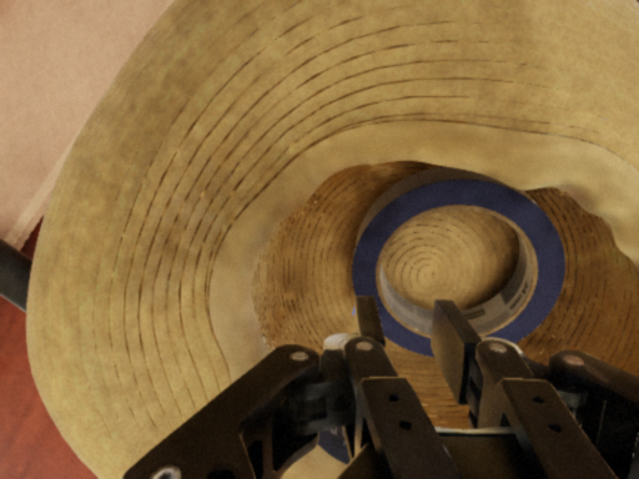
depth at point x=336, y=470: 18.8 centimetres
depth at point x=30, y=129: 25.5 centimetres
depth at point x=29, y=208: 26.9 centimetres
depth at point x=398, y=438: 8.1 centimetres
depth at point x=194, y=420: 9.1 centimetres
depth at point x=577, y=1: 14.2 centimetres
